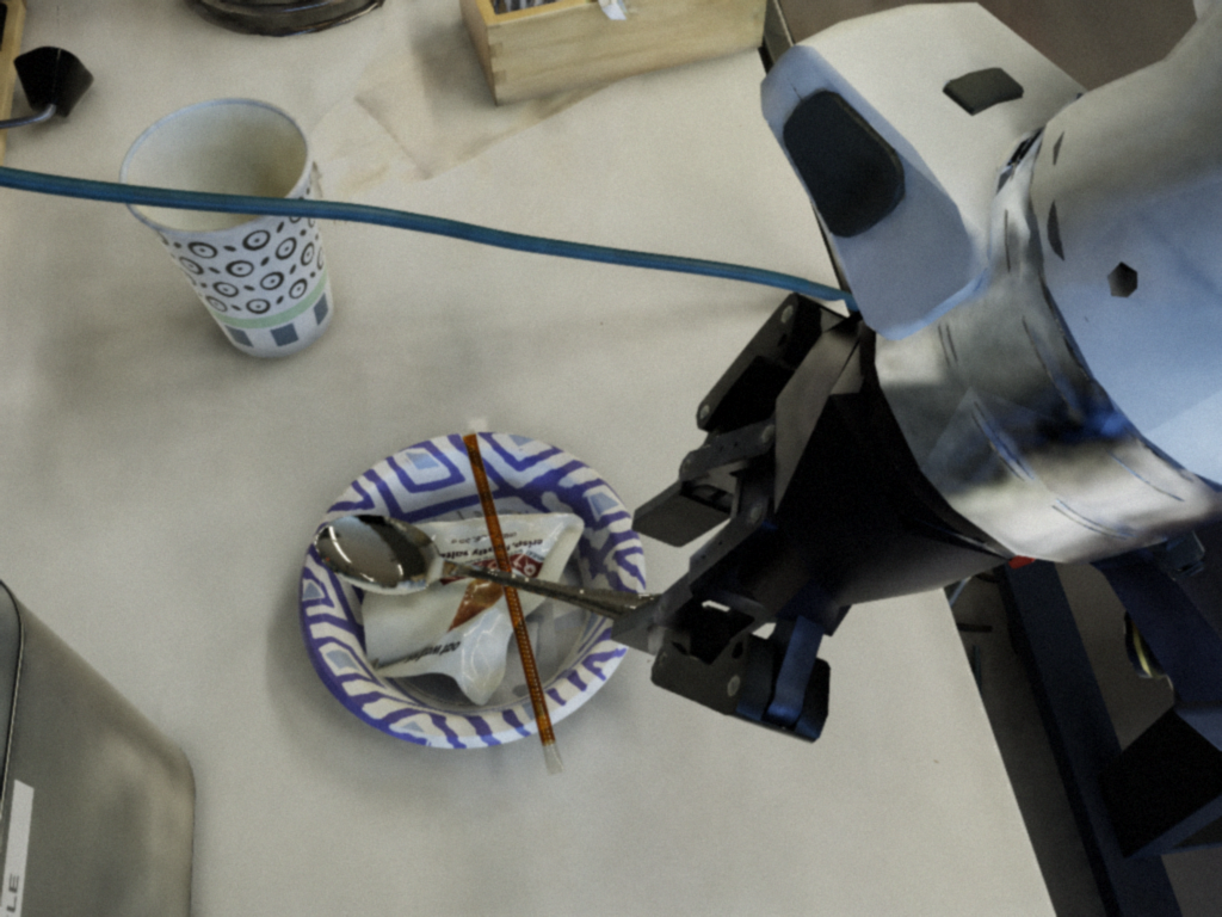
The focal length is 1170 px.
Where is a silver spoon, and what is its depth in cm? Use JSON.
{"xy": [374, 541], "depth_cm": 52.3}
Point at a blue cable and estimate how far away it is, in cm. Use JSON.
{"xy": [54, 185], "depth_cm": 47.4}
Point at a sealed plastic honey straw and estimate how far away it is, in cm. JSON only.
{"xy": [525, 651], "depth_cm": 48.4}
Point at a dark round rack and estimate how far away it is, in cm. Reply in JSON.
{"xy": [349, 18], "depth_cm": 75.7}
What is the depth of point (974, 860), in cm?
47.7
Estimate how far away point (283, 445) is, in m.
0.589
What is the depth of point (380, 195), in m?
0.677
